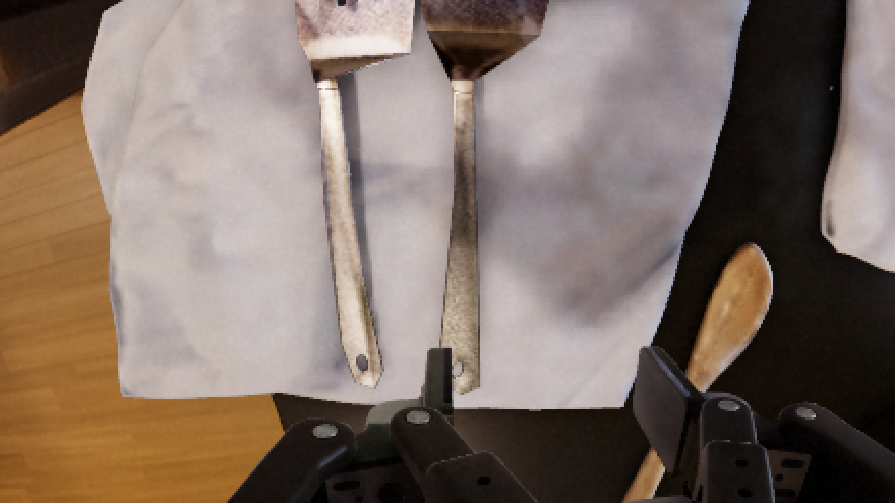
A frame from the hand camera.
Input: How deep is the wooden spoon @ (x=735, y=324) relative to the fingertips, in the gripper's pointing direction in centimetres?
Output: 14 cm
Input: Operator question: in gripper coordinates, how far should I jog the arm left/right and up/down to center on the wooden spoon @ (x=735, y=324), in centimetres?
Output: 14 cm right; 4 cm down
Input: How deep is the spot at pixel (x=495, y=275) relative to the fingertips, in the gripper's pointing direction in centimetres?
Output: 13 cm
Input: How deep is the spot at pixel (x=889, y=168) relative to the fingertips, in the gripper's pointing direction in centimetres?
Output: 13 cm
